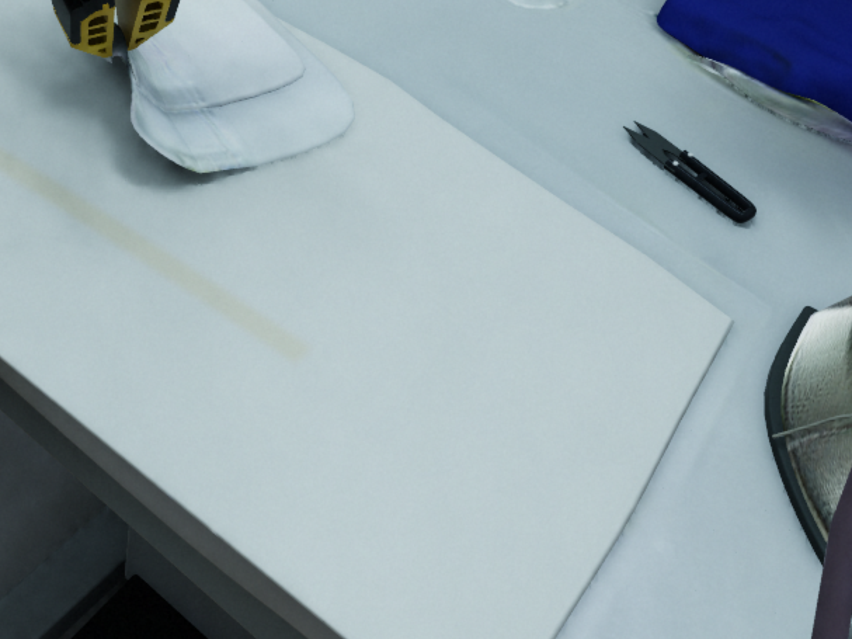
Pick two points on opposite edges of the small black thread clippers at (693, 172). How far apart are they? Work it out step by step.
Physical span ~ 8.8 cm
Edge pixels: (645, 136), (752, 217)
Apparent span = sqrt((752 - 645)**2 + (217 - 136)**2) = 134 px
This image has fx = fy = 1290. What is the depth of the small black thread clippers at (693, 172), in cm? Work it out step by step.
Distance from the camera = focal length * physical span / apparent span = 1290 * 8.8 / 134 = 84.7 cm
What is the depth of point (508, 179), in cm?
80.6
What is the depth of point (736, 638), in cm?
60.4
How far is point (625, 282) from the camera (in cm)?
75.4
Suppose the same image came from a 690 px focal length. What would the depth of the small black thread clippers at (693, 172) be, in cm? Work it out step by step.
Distance from the camera = focal length * physical span / apparent span = 690 * 8.8 / 134 = 45.3 cm
